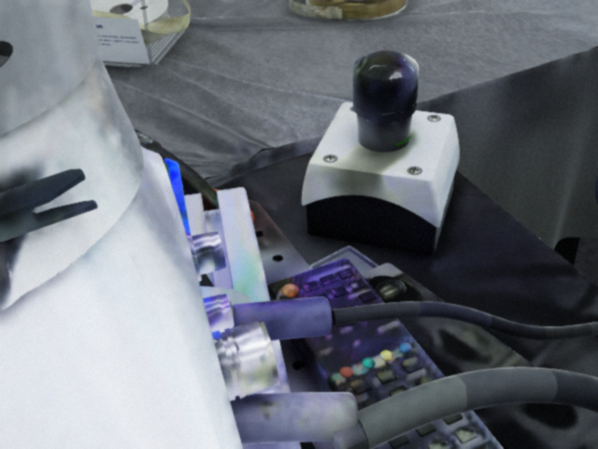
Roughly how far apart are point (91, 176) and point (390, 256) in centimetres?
27.2

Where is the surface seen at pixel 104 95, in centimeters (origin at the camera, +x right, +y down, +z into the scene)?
(-5.5, -3.7, 21.8)

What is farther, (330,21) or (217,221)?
(330,21)

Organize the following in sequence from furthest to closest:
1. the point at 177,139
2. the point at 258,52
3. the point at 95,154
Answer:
the point at 258,52 > the point at 177,139 > the point at 95,154

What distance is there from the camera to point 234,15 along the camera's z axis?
73.6 centimetres

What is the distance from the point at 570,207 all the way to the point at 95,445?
0.696 metres

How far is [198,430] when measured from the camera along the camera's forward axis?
19.9 cm

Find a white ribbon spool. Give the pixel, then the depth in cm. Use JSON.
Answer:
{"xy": [167, 24], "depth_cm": 64.8}

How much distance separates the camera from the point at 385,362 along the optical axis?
348mm

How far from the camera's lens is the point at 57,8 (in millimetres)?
190

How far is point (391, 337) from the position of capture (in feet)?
1.180

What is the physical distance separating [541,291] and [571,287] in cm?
1.7

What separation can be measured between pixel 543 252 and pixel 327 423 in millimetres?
244

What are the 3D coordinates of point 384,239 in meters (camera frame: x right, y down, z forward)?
(0.050, 0.009, 0.450)

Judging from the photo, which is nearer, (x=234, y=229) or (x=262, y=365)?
(x=262, y=365)

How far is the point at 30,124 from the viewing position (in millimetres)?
193

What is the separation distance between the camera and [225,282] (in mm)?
377

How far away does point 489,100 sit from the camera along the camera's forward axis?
628 mm
